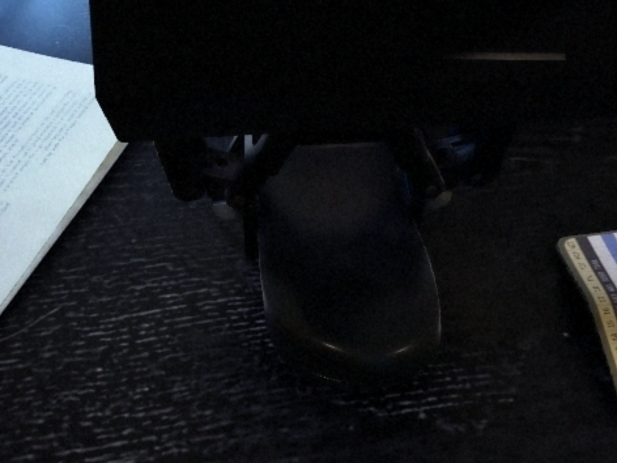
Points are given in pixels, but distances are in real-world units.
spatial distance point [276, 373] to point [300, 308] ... 1.8 in
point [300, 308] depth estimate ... 10.1 in
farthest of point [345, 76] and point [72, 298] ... Point [72, 298]
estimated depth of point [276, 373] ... 11.3 in
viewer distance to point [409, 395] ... 11.0 in
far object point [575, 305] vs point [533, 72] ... Point [575, 305]
